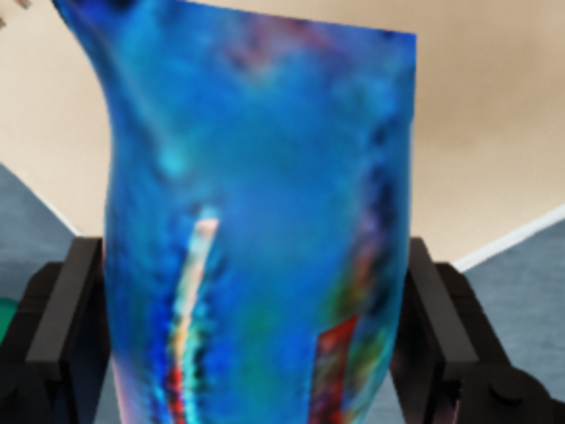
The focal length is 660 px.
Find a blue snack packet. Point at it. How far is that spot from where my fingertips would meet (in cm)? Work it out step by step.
Where the fingertips would meet: at (247, 281), depth ~ 13.5 cm
Blue snack packet: at (304, 227), depth ~ 10.4 cm
Forward = object depth - fingertip depth = 10.4 - 13.5 = -3.1 cm
Right of the fingertips ~ 0.8 cm
Down from the fingertips ~ -1.2 cm
Distance = sqrt(forward**2 + right**2 + down**2) = sqrt((-3.1)**2 + 0.8**2 + (-1.2)**2) = 3.4 cm
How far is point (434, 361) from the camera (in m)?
0.100
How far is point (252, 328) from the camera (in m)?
0.112
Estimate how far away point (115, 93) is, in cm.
10.1
